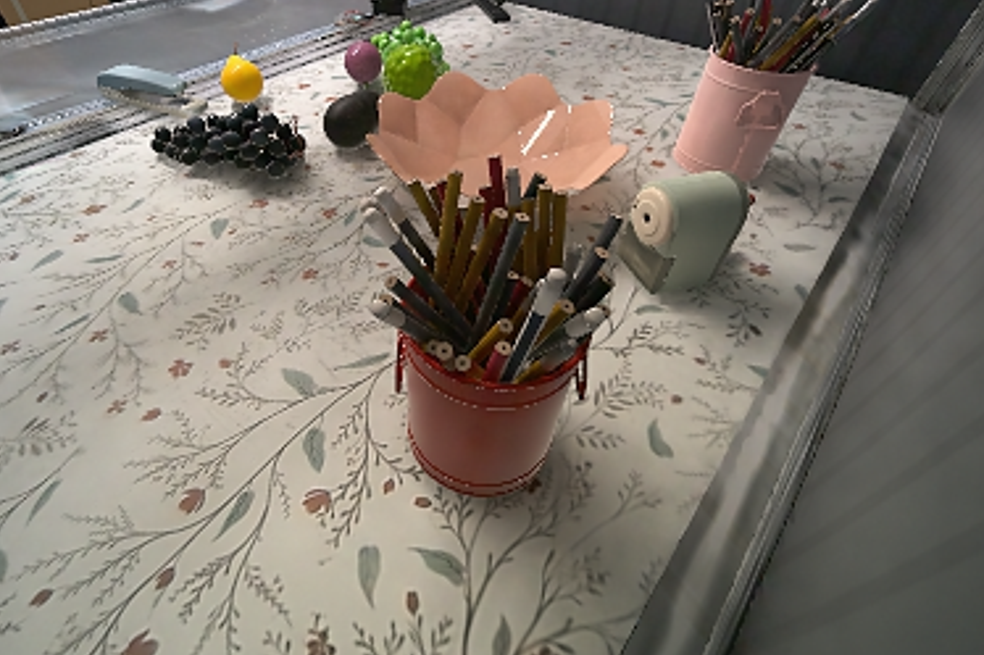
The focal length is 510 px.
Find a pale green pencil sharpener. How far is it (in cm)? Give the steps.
Pixel: (664, 222)
Opposite edges: (649, 291), (710, 171)
Size in the image = √((710 − 649)² + (291 − 171)²) = 135 px
True size ≈ 10.3 cm
Distance from the camera = focal length × true size ÷ size in the image = 510 × 10.3 ÷ 135 = 38.9 cm
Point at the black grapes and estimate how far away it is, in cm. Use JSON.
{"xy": [222, 143], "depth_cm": 50.8}
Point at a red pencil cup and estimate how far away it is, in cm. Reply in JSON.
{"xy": [472, 414], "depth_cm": 24.3}
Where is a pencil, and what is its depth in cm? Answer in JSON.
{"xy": [522, 222], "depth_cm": 21.9}
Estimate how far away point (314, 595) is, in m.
0.267
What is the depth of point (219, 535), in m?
0.288
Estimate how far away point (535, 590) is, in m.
0.268
